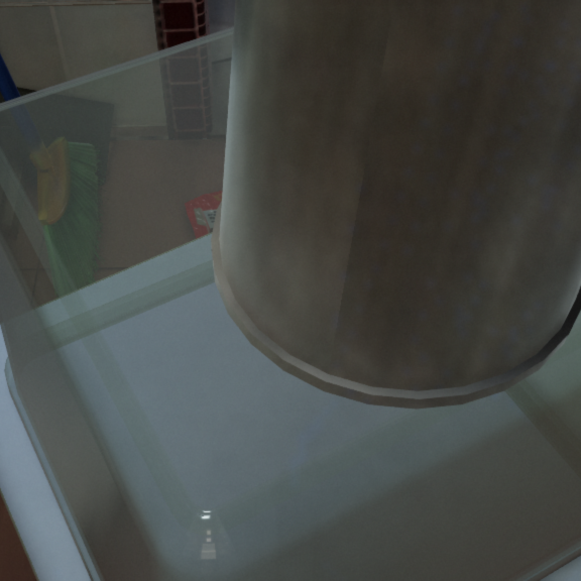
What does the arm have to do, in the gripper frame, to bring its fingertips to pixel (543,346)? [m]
right by 0.063 m / down by 0.036 m / forward by 0.071 m

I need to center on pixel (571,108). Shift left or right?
right

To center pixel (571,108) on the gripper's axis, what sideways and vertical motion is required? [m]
right by 0.046 m / up by 0.024 m

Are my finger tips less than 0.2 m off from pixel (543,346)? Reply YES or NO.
YES

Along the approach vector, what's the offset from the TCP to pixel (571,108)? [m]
roughly 0.039 m

